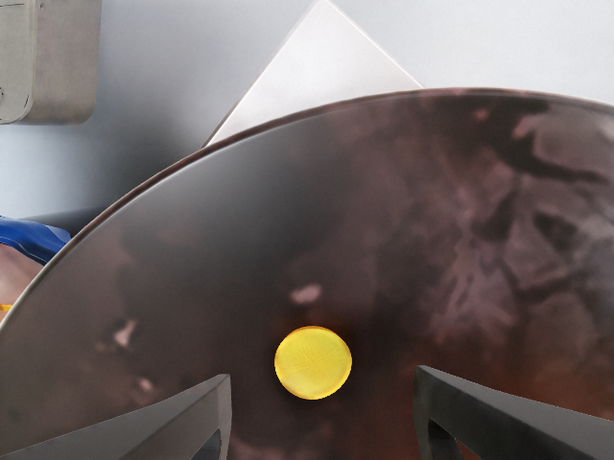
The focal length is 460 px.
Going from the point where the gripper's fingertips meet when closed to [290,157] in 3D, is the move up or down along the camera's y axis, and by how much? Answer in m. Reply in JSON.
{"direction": "up", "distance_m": 0.064}

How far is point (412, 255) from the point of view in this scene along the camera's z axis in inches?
5.52

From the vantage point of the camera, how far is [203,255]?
0.459 ft

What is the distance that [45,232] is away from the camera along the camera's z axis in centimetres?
55.8

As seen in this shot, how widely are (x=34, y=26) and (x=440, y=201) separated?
0.67 meters

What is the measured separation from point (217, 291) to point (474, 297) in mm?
81

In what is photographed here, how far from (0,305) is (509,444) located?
66.6 centimetres

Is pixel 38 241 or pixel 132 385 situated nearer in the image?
pixel 132 385

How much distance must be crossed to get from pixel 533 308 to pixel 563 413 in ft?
0.28

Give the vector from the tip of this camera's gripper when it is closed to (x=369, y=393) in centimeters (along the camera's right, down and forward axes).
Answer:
(1.7, 1.1, 3.2)

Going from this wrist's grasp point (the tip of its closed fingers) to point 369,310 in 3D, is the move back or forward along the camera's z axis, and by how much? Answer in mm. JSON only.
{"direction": "forward", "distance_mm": 25}

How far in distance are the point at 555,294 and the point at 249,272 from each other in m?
0.10

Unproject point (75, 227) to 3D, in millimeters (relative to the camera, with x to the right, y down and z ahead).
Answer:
(-344, -4, 675)

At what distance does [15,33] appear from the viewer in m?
0.60

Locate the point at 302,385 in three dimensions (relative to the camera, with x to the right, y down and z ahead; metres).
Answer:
(-0.001, 0.048, 0.140)

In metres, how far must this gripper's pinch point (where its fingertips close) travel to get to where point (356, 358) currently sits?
0.03

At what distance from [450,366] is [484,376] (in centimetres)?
1.2

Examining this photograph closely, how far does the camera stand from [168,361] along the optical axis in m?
0.15

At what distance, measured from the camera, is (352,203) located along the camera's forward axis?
13.7cm

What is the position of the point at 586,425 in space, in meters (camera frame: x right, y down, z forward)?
(0.038, 0.026, 0.061)

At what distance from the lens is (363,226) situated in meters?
0.14

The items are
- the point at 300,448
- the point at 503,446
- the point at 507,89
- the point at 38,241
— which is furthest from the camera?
the point at 38,241

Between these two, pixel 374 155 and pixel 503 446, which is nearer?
pixel 503 446

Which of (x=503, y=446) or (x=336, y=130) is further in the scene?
(x=336, y=130)

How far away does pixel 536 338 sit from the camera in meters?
0.15

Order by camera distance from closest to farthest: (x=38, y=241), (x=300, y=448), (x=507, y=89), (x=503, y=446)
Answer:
(x=503, y=446)
(x=507, y=89)
(x=300, y=448)
(x=38, y=241)

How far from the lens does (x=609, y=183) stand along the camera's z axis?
0.445 feet
